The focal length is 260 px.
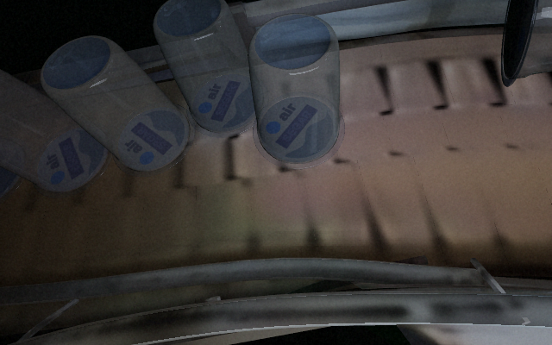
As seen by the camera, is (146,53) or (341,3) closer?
(341,3)

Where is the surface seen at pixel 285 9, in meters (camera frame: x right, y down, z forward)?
(0.007, -0.129, 0.206)

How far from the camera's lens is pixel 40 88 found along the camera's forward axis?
0.818 feet

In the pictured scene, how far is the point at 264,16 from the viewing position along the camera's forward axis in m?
0.208

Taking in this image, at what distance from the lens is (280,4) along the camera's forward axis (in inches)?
8.05

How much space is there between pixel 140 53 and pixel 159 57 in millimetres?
23

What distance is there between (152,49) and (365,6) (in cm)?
19.3

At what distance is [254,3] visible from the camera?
8.13 inches

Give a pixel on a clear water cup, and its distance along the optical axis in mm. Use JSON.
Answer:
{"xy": [289, 122], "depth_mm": 157}

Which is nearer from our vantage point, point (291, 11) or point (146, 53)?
point (291, 11)

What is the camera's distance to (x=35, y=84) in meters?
0.245

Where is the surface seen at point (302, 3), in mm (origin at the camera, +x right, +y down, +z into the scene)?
(21, -133, 205)

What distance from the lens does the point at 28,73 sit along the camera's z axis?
0.251 metres

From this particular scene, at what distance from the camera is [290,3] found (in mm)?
204

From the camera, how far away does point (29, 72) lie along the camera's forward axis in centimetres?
25.2

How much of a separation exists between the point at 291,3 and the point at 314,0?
0.060ft

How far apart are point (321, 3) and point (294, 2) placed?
21mm
